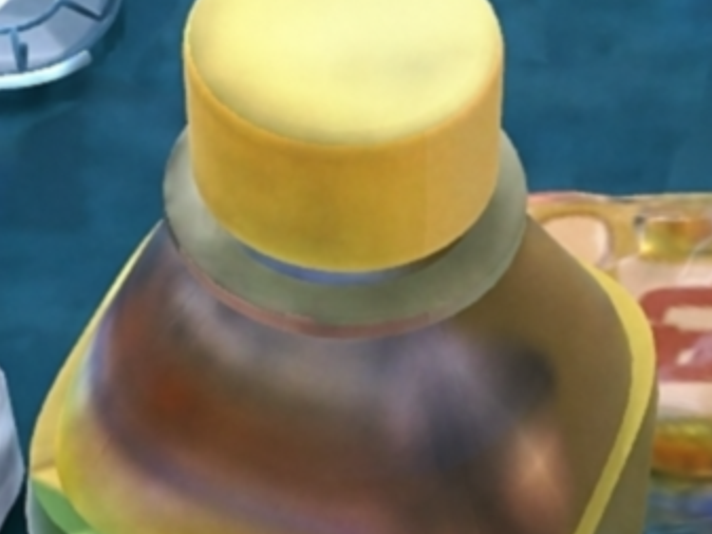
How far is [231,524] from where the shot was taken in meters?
0.294

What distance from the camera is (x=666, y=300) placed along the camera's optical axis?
446mm

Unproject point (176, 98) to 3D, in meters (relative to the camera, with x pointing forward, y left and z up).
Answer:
(0.549, 0.033, 0.032)

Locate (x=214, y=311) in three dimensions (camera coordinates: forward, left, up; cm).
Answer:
(29.1, 1.4, -0.4)

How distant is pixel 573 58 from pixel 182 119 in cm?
7.5

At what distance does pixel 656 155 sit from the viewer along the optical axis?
1.781 feet

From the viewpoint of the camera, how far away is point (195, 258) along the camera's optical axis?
28.3 centimetres

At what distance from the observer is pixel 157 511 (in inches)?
11.72

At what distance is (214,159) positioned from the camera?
0.275 meters

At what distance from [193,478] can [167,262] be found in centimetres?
2.2

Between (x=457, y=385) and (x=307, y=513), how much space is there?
20mm

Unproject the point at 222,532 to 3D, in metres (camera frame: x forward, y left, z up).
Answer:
(0.295, 0.013, -0.027)

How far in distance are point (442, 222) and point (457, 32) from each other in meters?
0.018

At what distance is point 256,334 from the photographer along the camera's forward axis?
28.8 cm

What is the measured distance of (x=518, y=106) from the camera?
55.0cm

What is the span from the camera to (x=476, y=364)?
291 mm

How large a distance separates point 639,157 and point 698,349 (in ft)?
0.346
